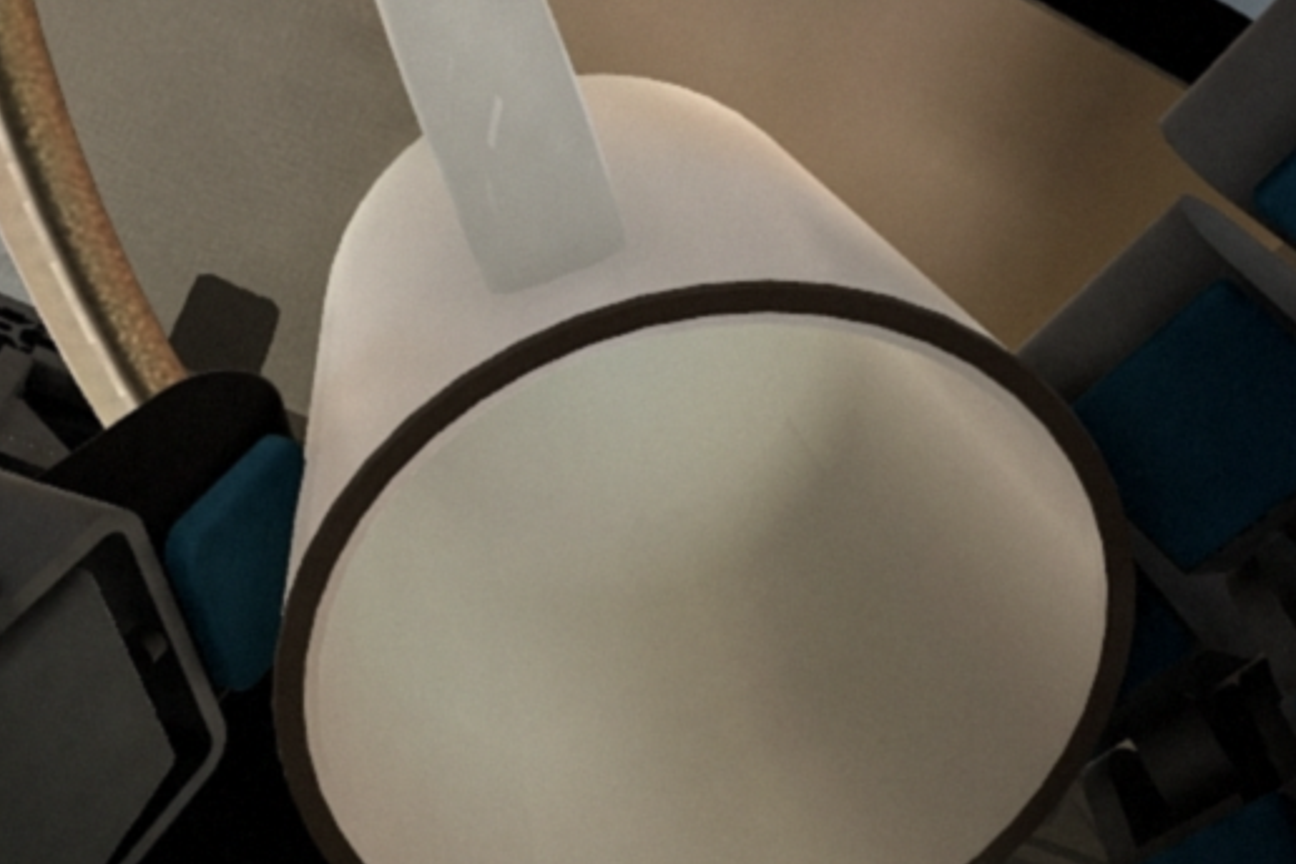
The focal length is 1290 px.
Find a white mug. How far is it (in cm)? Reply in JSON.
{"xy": [561, 601], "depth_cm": 19.0}
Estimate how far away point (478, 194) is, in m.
0.10
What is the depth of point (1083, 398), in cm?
12.4
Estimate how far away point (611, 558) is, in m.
0.20
